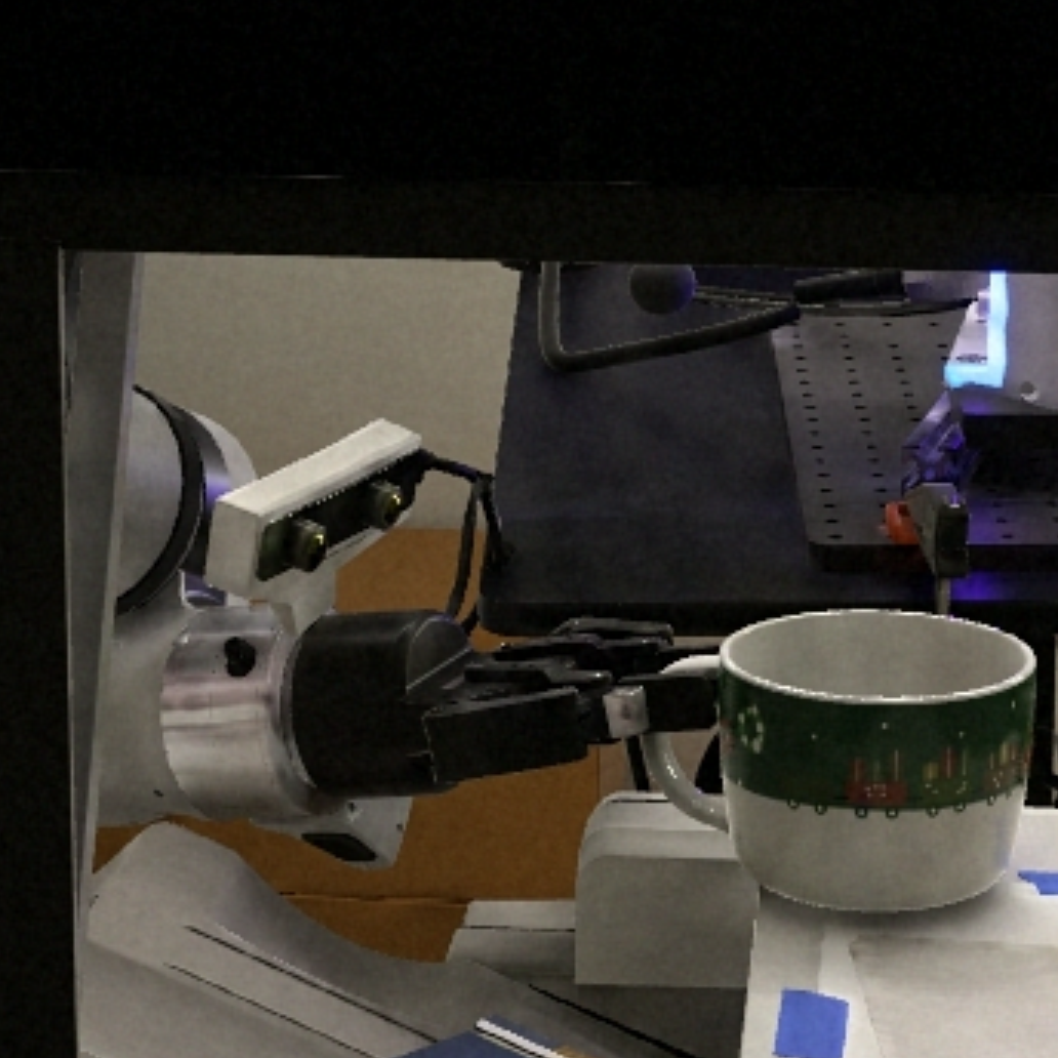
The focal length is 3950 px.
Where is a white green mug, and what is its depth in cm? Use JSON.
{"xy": [875, 721], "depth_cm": 143.6}
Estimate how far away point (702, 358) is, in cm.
211.7
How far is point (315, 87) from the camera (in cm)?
77.8
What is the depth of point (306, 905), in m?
3.437
